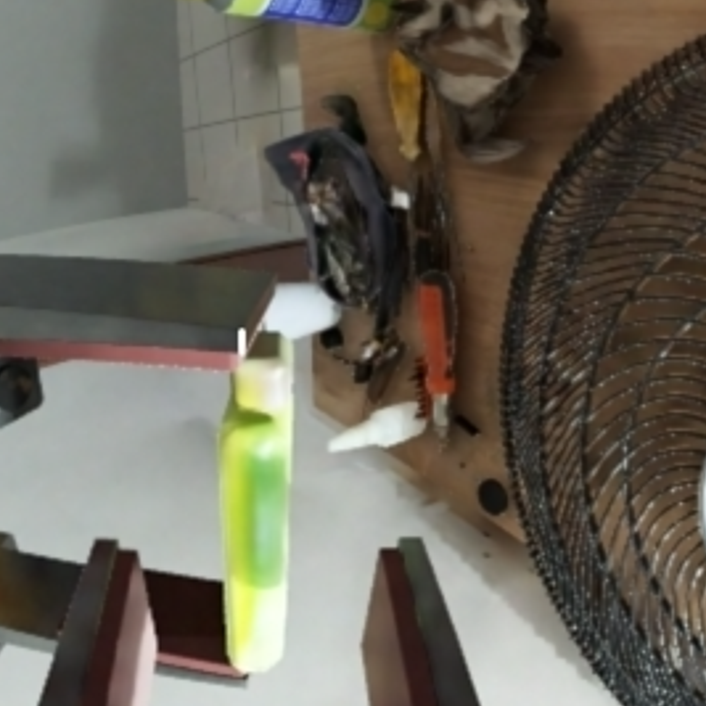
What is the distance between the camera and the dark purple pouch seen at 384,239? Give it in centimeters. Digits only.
61.4
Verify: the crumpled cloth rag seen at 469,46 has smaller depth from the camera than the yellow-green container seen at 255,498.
No.
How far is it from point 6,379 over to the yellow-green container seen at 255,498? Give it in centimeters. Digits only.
8.5
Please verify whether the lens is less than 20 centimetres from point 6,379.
Yes.
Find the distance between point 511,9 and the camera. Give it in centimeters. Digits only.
37.5
